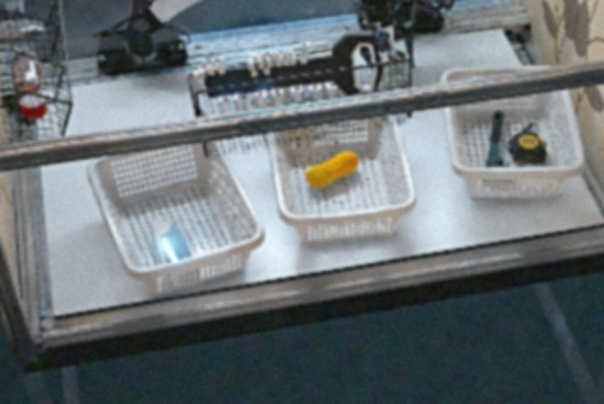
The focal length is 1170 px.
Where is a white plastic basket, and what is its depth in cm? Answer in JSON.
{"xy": [211, 267], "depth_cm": 217.6}
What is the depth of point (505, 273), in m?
2.364
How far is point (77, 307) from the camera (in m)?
2.172
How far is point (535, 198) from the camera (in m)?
2.399
